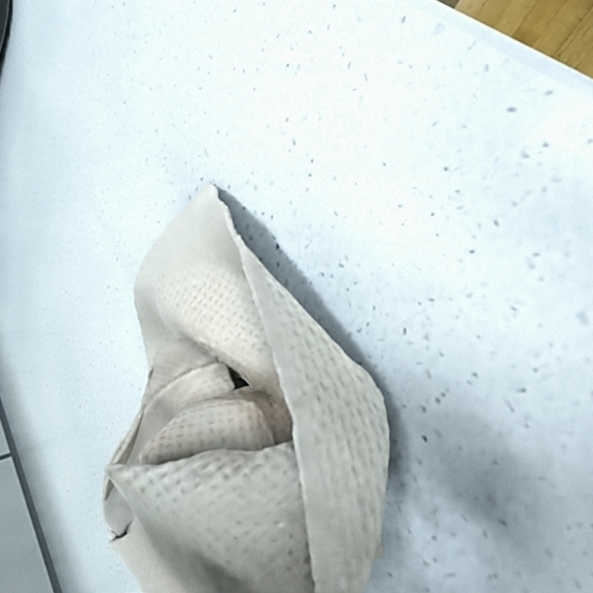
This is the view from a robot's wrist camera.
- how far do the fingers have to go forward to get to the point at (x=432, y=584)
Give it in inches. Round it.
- 1 inch
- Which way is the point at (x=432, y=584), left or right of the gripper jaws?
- right
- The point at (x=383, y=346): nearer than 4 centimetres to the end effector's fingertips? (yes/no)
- no
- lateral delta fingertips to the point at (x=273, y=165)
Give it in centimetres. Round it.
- 2 centimetres to the left
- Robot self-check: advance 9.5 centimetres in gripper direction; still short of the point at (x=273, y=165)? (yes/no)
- no
